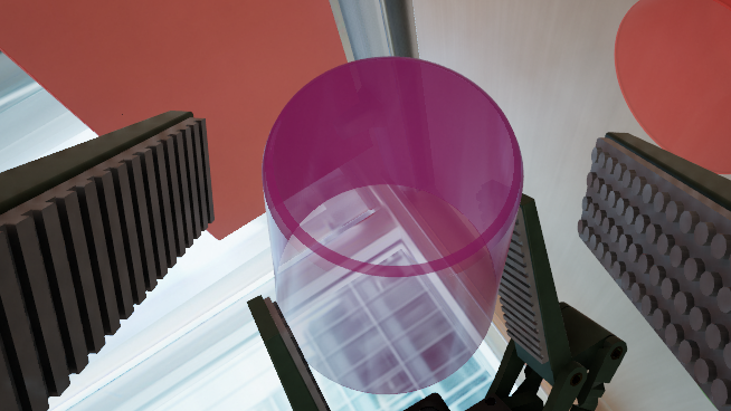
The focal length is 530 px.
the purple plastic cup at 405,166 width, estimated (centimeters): 5
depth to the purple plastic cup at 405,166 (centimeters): 11
